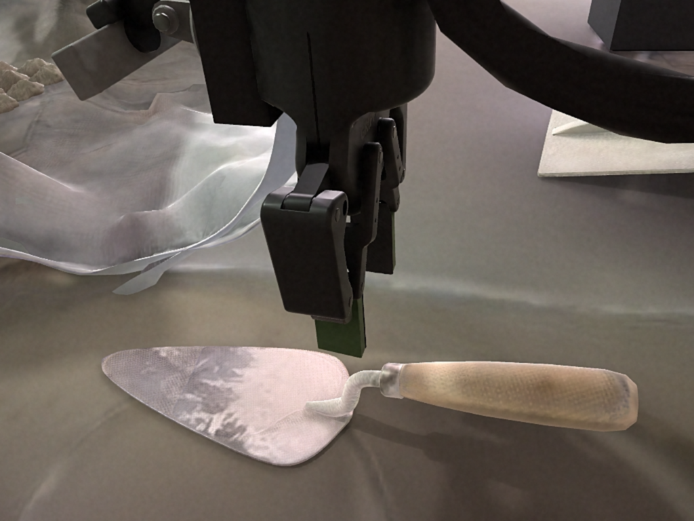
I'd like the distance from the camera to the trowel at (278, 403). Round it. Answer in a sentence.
That's 16 in.
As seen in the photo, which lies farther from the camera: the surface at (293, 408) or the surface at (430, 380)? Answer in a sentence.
The surface at (293, 408) is further.
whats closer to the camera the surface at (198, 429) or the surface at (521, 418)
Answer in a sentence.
The surface at (521, 418) is nearer the lens.
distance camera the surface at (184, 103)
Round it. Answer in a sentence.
That's 28 in.
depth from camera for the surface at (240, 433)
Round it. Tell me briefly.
Roughly 15 in.
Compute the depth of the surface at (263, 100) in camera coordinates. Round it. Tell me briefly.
About 10 in.
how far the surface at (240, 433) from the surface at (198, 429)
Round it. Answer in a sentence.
I get 1 in.
